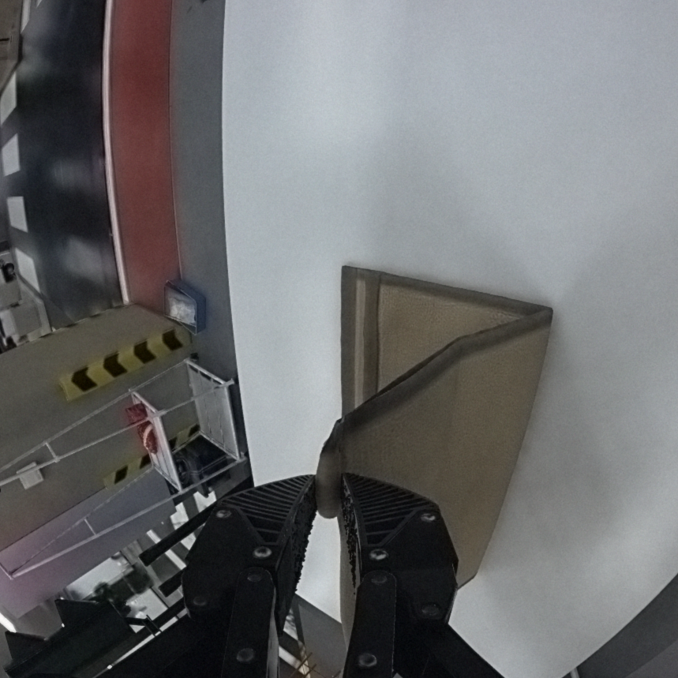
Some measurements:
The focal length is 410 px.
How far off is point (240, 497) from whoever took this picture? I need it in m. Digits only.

0.129

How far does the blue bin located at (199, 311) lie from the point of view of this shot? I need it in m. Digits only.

2.000

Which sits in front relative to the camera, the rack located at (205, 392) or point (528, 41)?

point (528, 41)

